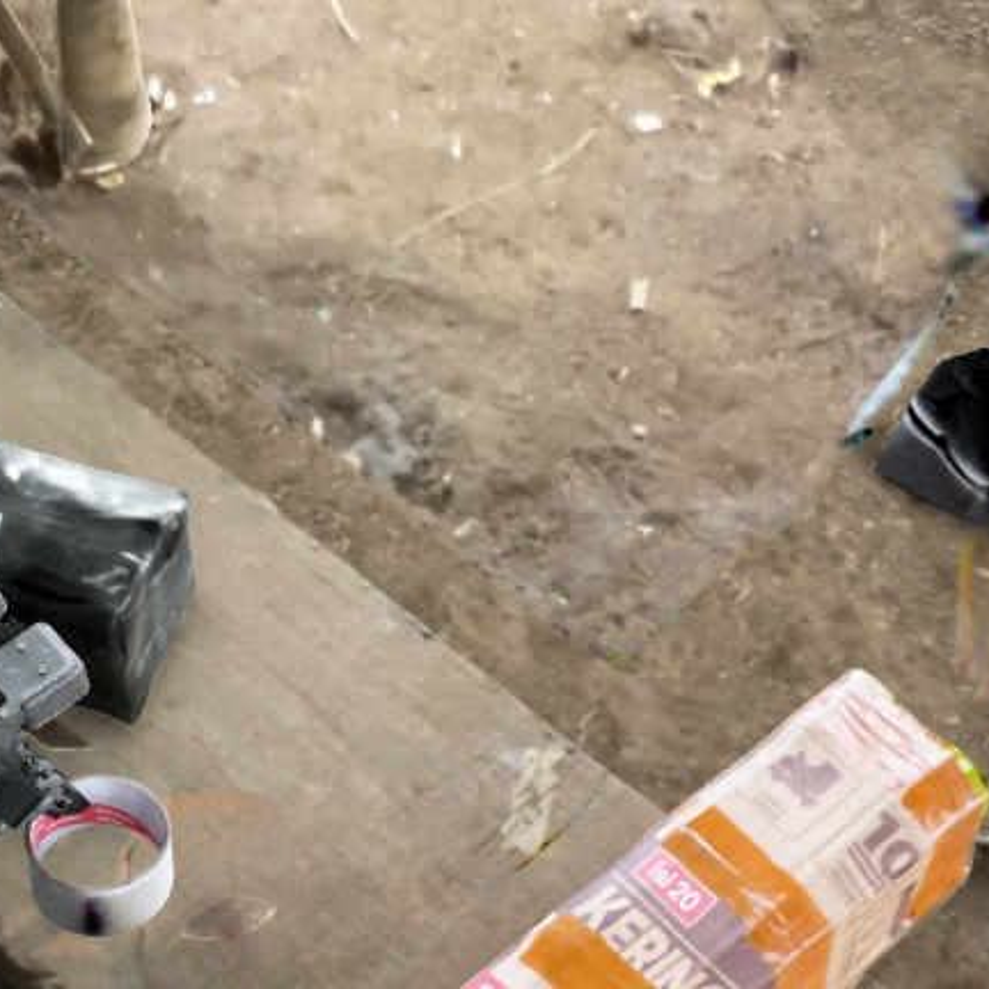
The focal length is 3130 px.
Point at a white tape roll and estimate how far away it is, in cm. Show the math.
Location: (127, 797)
Opposite edges: (95, 774), (103, 935)
Span in the image = sqrt((103 - 95)^2 + (935 - 774)^2) = 161 px
Physical span: about 9.1 cm
Distance from the camera = focal length * physical span / span in the image = 3130 * 9.1 / 161 = 176.9 cm
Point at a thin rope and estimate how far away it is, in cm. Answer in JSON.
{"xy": [980, 836], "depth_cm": 223.7}
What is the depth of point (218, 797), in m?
1.948
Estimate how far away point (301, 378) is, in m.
2.529
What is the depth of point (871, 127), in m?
2.764
